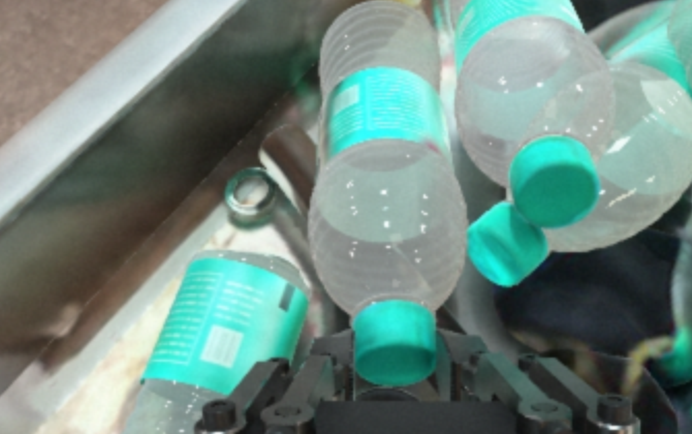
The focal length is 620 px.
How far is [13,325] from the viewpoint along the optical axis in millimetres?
286

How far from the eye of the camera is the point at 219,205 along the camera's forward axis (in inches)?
13.81

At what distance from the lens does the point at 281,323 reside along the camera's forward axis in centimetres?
26.9

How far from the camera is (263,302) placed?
265mm

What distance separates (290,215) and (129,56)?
0.111m

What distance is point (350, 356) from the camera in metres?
0.179

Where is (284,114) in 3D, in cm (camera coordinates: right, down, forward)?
(-3.6, -5.9, 37.9)

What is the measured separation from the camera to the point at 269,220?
34.6cm

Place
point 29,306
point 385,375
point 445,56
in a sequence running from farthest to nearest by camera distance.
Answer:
point 445,56 → point 29,306 → point 385,375

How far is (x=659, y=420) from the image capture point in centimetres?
25.2

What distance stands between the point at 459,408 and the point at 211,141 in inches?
9.66

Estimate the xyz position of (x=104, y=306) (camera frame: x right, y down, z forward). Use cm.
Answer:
(-12.4, 4.7, 32.4)

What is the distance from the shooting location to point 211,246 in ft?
1.111

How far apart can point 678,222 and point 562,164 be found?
0.562ft

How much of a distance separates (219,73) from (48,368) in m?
0.169

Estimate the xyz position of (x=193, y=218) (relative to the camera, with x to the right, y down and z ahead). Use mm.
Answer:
(-83, 2, 347)

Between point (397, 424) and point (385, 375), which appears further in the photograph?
point (385, 375)

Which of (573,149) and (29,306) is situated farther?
(29,306)

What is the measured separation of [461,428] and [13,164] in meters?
0.221

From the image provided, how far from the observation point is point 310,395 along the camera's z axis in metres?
0.131

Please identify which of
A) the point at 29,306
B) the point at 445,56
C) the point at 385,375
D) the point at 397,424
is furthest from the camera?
the point at 445,56

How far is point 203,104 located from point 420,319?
0.174 metres
